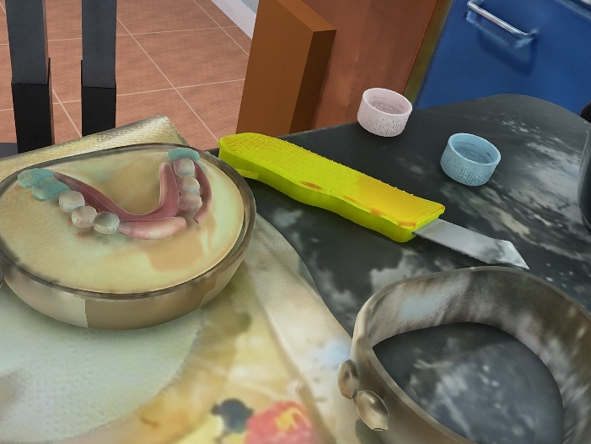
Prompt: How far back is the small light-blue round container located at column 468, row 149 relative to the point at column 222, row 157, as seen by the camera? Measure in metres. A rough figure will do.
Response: 0.05 m.

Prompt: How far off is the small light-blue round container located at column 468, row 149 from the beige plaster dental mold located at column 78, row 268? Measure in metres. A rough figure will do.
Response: 0.25 m.

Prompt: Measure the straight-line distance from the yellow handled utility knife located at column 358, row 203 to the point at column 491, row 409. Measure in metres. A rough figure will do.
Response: 0.11 m.

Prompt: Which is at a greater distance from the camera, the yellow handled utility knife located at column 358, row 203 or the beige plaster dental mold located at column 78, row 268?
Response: The yellow handled utility knife.

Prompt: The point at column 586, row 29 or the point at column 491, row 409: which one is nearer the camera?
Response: The point at column 491, row 409.

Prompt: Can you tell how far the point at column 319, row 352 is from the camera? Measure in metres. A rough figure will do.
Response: 0.25 m.

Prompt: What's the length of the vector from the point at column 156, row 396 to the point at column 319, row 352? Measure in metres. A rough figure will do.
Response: 0.07 m.

